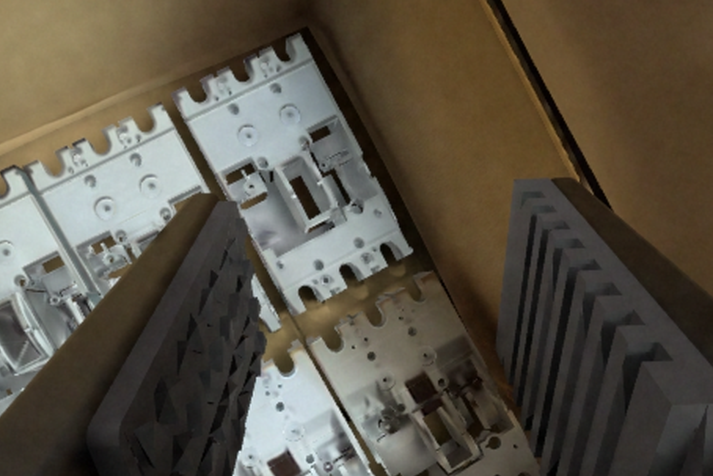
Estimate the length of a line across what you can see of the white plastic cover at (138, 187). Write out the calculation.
True size ≈ 7.5 cm
Endpoints: (59, 233), (191, 158)
Apparent size = √((191 - 59)² + (233 - 158)²) = 152 px
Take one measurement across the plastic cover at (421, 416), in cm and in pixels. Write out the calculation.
True size ≈ 7.5 cm
Endpoints: (369, 448), (491, 375)
Apparent size = √((491 - 369)² + (448 - 375)²) = 142 px
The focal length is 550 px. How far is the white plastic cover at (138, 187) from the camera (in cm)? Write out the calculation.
Distance = focal length × true size / apparent size = 550 × 7.5 / 152 = 27.1 cm
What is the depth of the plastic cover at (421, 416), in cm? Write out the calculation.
Distance = focal length × true size / apparent size = 550 × 7.5 / 142 = 29.0 cm
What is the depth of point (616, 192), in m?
0.152
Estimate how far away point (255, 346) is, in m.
0.071
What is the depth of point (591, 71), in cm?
14.6
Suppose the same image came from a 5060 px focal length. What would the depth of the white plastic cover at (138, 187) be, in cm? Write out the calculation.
Distance = focal length × true size / apparent size = 5060 × 7.5 / 152 = 249.7 cm
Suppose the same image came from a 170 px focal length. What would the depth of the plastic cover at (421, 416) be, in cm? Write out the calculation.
Distance = focal length × true size / apparent size = 170 × 7.5 / 142 = 9.0 cm
